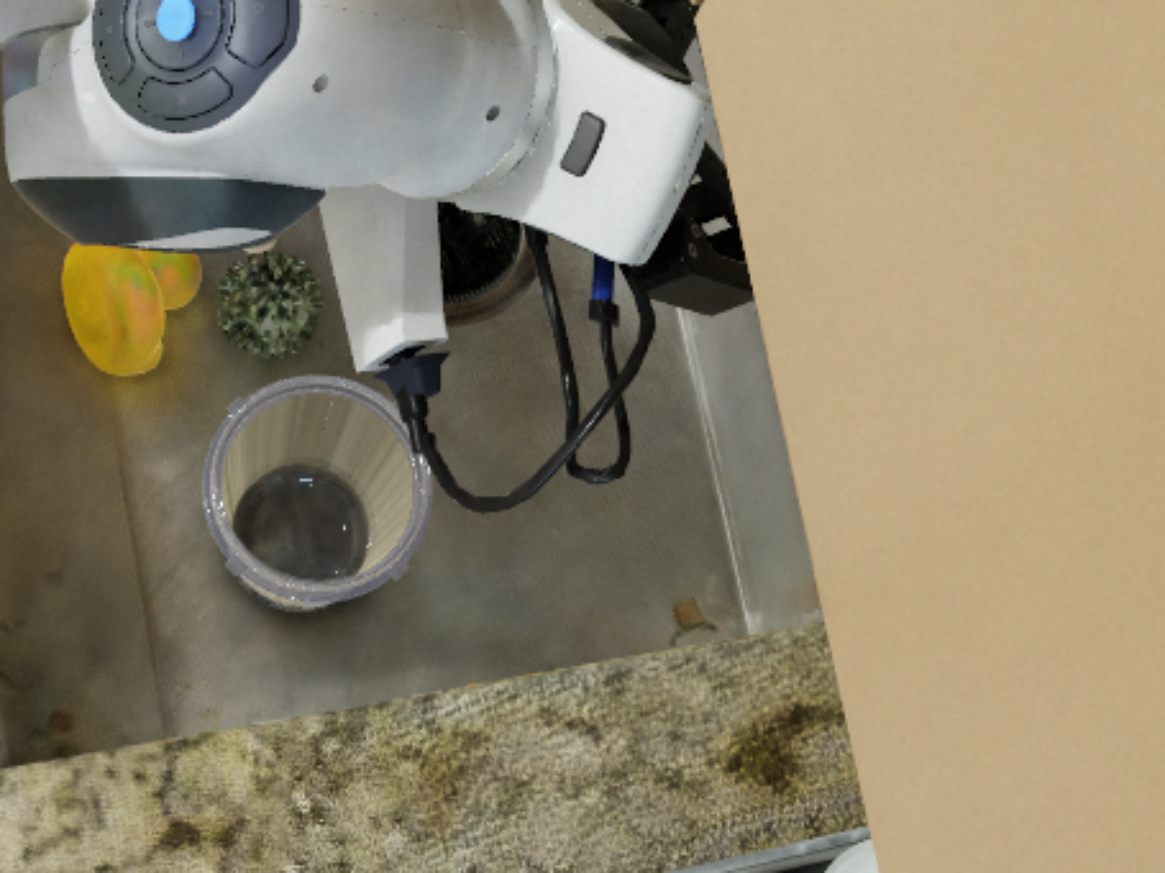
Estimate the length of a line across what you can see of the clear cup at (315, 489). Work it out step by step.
True size: about 10.3 cm
Edge pixels: (271, 384), (360, 593)
Size in the image = sqrt((360 - 271)^2 + (593 - 384)^2) = 227 px
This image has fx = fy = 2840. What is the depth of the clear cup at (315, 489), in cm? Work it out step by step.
Distance = focal length * true size / size in the image = 2840 * 10.3 / 227 = 128.9 cm
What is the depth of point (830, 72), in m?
0.600
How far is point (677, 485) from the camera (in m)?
1.451
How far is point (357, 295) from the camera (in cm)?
104.9
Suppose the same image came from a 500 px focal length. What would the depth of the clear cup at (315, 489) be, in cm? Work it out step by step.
Distance = focal length * true size / size in the image = 500 * 10.3 / 227 = 22.7 cm
